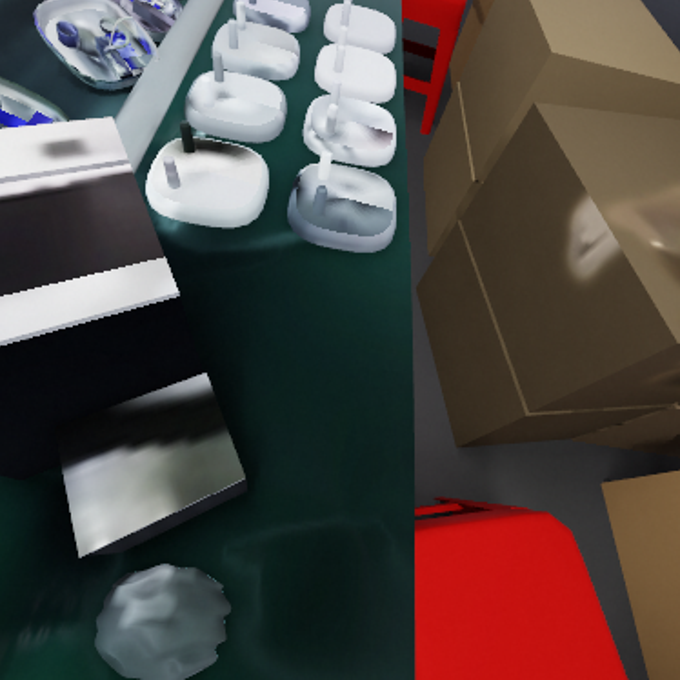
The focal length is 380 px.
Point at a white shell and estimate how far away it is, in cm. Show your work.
Location: (208, 170)
Edges: (154, 158), (263, 207)
Apparent size = √((263 − 154)² + (207 − 158)²) = 120 px
True size ≈ 11.2 cm
Depth = focal length × true size / apparent size = 380 × 11.2 / 120 = 35.5 cm
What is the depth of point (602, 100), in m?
0.902
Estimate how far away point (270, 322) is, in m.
0.313
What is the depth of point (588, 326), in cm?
64.6
